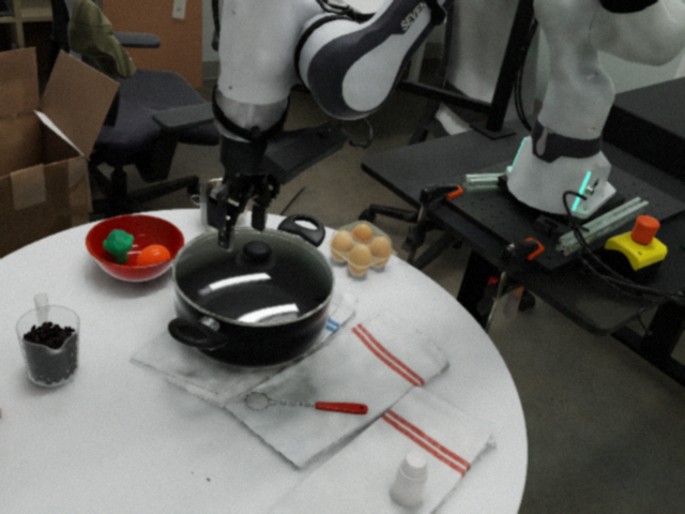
[request] Say the depth of the clear measuring cup at [51, 366]. [centimeters]
[reply] The clear measuring cup at [51, 366] sits 98 centimeters from the camera.
[request] i need the depth for the black pot at [224, 350]
[centimeters]
[reply] The black pot at [224, 350] appears at a camera distance of 104 centimeters.
[request] What is the depth value of the yellow emergency stop box at [630, 253]? [centimeters]
[reply] The yellow emergency stop box at [630, 253] is at a depth of 121 centimeters.
[request] Give me the range from the camera to the white salt shaker at [402, 493]. [centimeters]
[reply] Looking through the camera, the white salt shaker at [402, 493] is about 91 centimeters away.
